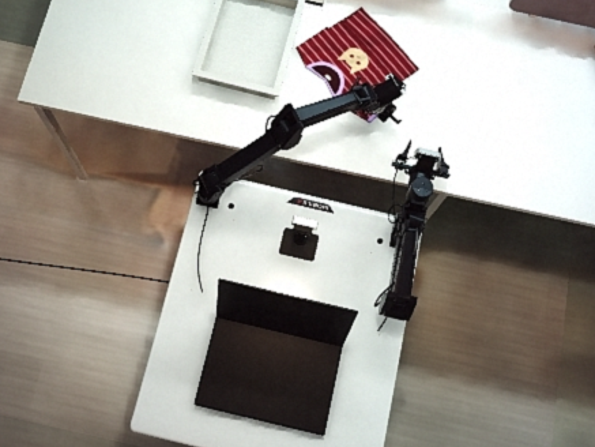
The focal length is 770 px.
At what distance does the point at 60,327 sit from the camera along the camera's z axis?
2.97 meters

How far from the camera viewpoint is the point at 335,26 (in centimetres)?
256.5

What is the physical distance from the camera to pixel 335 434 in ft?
7.22

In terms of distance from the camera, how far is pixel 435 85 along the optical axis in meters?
2.54

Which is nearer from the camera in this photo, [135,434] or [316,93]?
[316,93]

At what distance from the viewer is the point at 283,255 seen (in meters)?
2.34

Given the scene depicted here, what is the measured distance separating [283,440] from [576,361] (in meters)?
1.44

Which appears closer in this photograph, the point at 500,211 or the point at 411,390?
the point at 411,390

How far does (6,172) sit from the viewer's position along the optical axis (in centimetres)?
312.9

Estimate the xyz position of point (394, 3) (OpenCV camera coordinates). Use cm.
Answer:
(32.7, -74.5, 261.2)

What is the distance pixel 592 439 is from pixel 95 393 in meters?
1.90

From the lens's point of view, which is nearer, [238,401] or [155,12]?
[238,401]

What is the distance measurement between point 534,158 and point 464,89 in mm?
317

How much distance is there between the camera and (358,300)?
231.5 centimetres

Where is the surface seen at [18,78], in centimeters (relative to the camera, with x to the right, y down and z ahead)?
(-118.9, -61.8, 324.9)

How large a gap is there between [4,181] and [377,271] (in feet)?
5.46

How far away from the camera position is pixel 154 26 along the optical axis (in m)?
2.53
